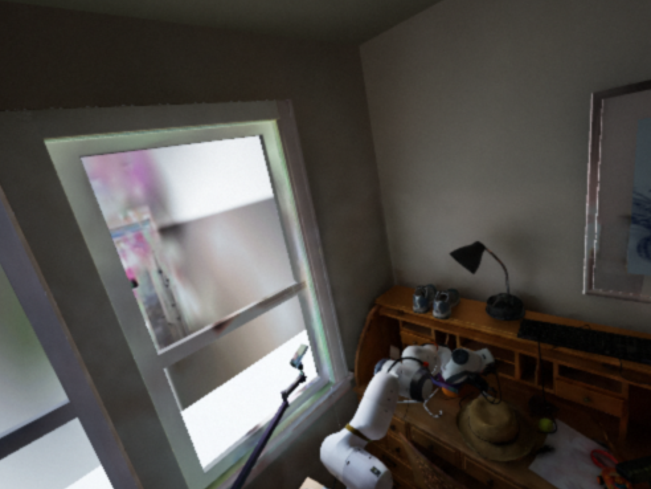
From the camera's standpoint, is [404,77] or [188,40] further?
[404,77]

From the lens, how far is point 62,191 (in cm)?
90.3

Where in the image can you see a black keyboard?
(584,339)

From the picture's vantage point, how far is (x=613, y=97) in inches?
42.70

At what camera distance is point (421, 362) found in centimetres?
112.6

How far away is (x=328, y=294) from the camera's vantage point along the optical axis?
1670 millimetres

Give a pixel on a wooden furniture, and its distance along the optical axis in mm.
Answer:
(494, 479), 1285 mm

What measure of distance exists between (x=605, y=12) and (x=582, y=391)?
139.0cm

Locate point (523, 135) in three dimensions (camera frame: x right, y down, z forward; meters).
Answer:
(0.845, -0.463, 1.312)

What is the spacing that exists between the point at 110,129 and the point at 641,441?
2.239 metres

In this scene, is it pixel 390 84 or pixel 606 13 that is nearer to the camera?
pixel 606 13

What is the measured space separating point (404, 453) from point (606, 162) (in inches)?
65.30

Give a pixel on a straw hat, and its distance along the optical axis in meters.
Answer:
(483, 431), 1.312 meters

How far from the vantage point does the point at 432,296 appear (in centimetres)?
171.4

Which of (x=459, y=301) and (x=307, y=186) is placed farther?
(x=459, y=301)

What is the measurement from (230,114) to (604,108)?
1.388 metres

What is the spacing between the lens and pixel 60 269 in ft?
2.989

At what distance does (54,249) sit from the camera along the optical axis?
35.44 inches

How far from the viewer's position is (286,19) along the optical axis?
1236mm

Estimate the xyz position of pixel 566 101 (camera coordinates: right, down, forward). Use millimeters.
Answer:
(924, -546, 1177)

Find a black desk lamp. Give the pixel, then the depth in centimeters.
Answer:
(496,305), 149.3 centimeters
